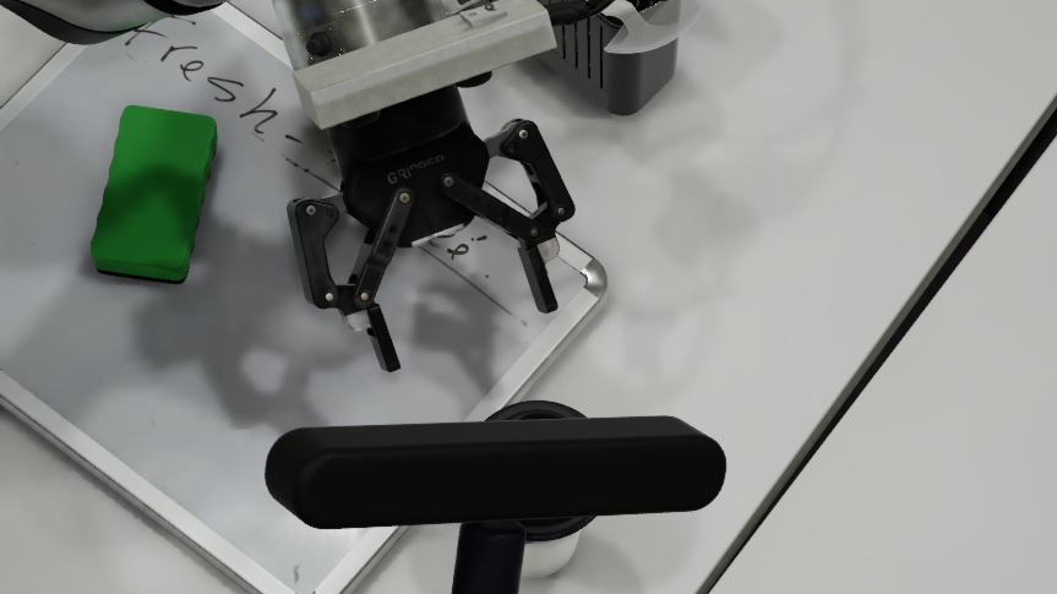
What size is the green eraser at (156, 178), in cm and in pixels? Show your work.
Real span ~ 10.6 cm
Endpoints: (134, 279), (172, 110)
Span in the image = sqrt((172 - 134)**2 + (279 - 110)**2) = 173 px
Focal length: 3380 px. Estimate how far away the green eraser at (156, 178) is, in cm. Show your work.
Depth = focal length * real span / span in the image = 3380 * 10.6 / 173 = 207.1 cm
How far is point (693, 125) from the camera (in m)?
2.034
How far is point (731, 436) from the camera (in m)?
1.941
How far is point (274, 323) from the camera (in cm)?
194.9
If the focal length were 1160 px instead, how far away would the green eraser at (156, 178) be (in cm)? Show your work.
Depth = focal length * real span / span in the image = 1160 * 10.6 / 173 = 71.1 cm
